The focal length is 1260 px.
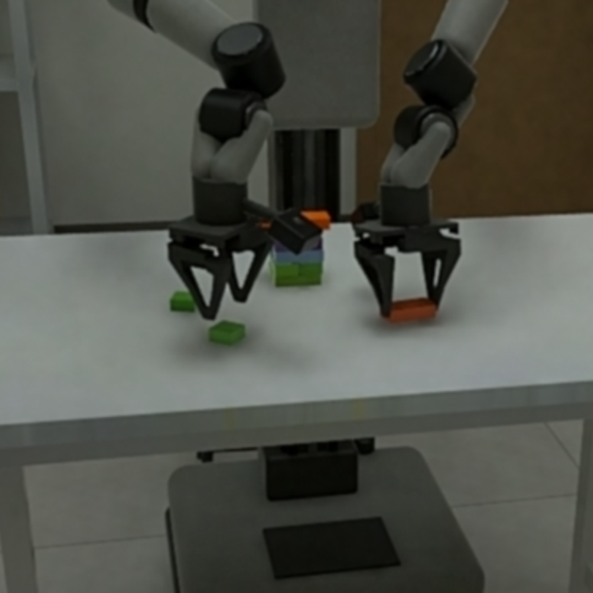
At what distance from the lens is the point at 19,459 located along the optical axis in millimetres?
1252

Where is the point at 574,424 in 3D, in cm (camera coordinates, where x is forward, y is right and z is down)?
(285.5, 64.0, 29.4)

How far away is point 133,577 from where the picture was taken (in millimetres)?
2297

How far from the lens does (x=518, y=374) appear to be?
128.7 centimetres

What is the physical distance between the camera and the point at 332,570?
6.347 feet

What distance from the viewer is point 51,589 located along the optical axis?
2270mm

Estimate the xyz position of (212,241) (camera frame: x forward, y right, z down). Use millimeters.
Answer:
(1290, -81, -53)

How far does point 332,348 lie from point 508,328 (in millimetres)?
206

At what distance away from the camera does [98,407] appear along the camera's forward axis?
48.27 inches

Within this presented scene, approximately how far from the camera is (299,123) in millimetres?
1824

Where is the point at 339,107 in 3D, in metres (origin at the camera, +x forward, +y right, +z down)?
(1.822, 0.063, -0.264)

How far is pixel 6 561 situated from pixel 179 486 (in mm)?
458

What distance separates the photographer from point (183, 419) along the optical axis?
1219 mm

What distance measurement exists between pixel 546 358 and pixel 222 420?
1.159 feet

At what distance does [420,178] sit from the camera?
136.9 centimetres
